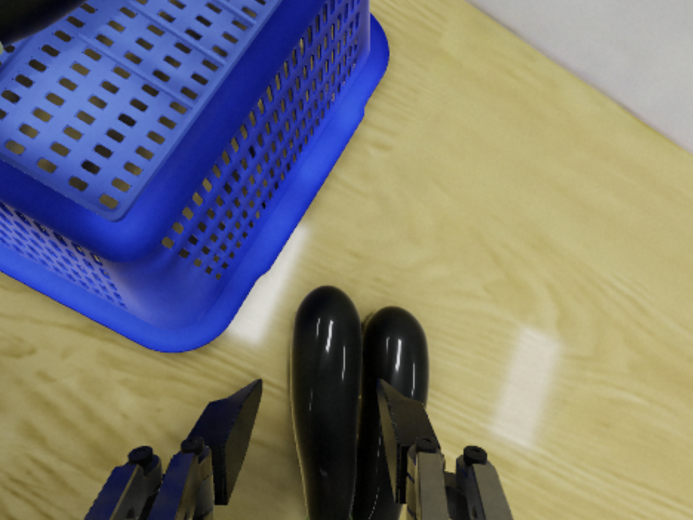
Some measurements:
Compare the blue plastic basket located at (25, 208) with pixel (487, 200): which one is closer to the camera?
the blue plastic basket located at (25, 208)
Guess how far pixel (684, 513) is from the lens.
roughly 303 millimetres
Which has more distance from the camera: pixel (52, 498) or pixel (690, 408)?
pixel (690, 408)
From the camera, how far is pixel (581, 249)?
roughly 310 millimetres
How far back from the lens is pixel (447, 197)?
roughly 289 millimetres
